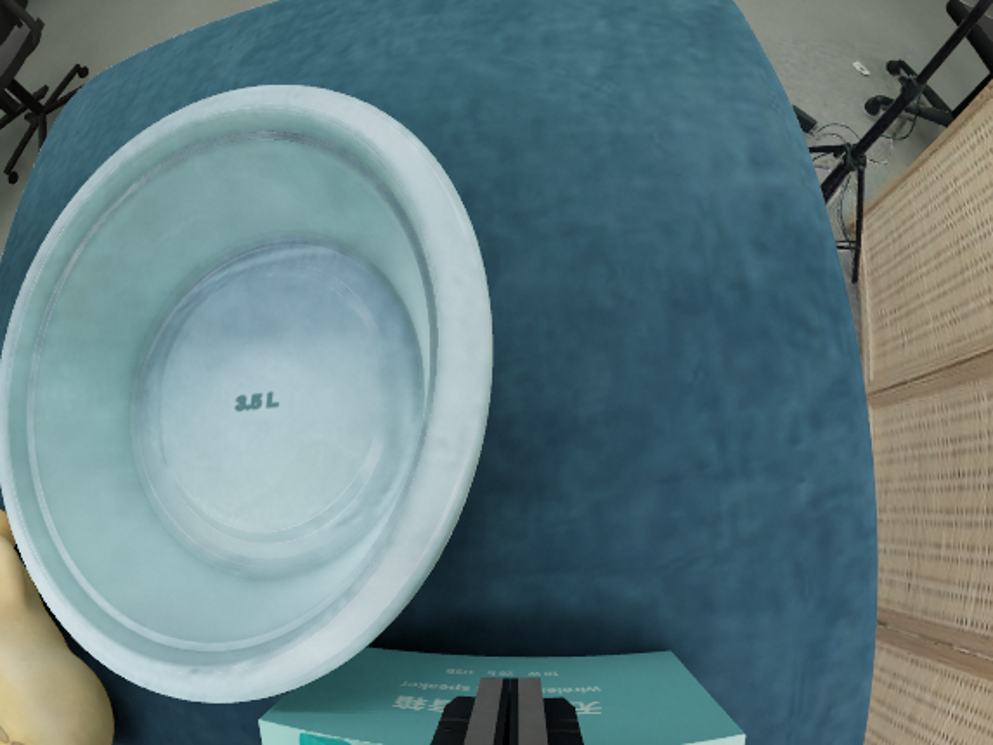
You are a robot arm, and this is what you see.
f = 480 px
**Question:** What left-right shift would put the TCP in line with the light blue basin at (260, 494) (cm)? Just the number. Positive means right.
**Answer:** -13.2

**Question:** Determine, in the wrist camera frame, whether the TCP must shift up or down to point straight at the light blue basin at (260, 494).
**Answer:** up

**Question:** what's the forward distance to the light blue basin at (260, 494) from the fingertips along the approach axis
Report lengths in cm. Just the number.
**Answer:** 12.4

